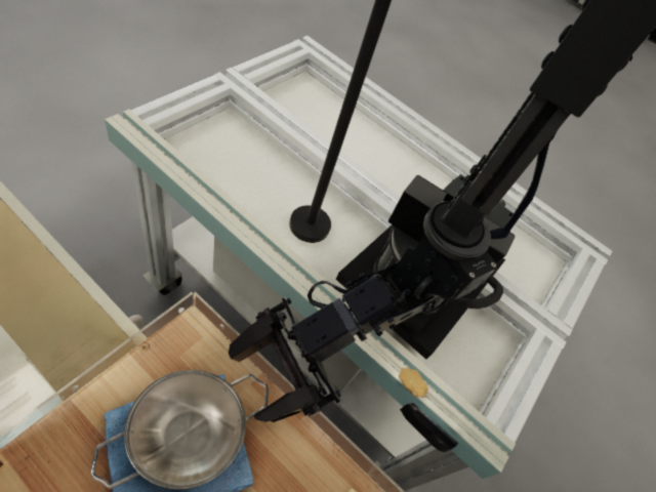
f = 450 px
### which one is more distant the surface at x=558, y=96 or the surface at x=432, y=298
Use a full sentence.
From the camera's viewpoint, the farther of the surface at x=558, y=96 and the surface at x=432, y=298 is the surface at x=432, y=298.

### What distance separates the surface at x=273, y=75 from the camera? I need it in m. Answer in a sentence.
The distance from the camera to the surface at x=273, y=75 comes out to 0.789 m.

### How far away from the viewer does the silver metal pot at x=197, y=418 sit? I need it in m. Use a full sentence.
In camera coordinates, the silver metal pot at x=197, y=418 has a depth of 0.405 m.

